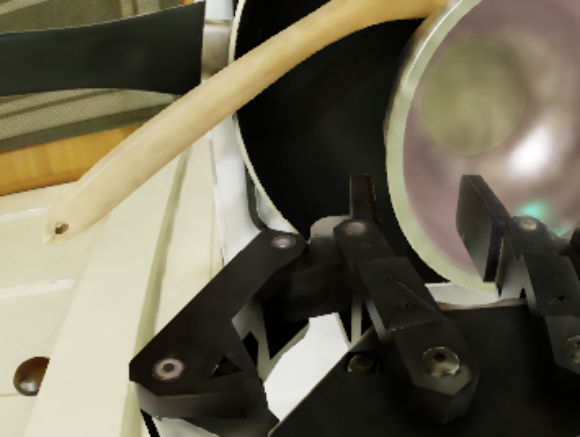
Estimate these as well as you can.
(1) Any idea how far point (180, 184) is from point (430, 81)? (in cm)
Solution: 59.2
(2) Which is farther from the spot the photo was taken from, point (494, 347) or point (111, 185)?
Solution: point (111, 185)
(3) Point (111, 185) is how far from point (129, 187)? (in cm)
Solution: 0.9
(4) How much further from the camera does point (180, 184) appear to be than point (321, 25)? (in cm)
Solution: 59.0
